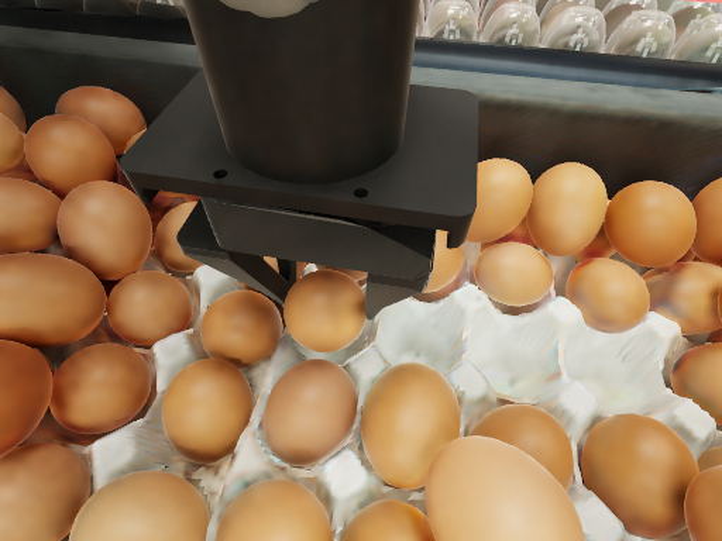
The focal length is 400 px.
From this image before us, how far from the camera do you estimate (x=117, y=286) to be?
20.5cm

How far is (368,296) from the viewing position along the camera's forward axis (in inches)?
5.95

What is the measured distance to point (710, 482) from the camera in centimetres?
13.5

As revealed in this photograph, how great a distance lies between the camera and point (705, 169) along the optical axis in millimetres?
232

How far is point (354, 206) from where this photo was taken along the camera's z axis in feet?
0.354

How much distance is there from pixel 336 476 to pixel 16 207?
203 millimetres

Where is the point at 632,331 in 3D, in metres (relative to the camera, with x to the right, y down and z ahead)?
(0.144, 0.033, 0.214)

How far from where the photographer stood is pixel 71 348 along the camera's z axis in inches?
7.86

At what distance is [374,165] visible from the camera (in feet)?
0.374

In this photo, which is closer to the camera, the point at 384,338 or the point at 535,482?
the point at 535,482

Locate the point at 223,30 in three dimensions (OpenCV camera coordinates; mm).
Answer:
(-29, -50, 84)

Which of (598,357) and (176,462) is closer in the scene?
(176,462)

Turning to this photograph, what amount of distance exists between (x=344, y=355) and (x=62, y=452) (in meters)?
0.139

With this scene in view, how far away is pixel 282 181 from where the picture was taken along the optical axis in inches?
4.38

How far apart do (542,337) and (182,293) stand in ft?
0.645

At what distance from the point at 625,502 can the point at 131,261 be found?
0.248 metres

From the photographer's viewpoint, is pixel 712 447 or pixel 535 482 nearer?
pixel 535 482
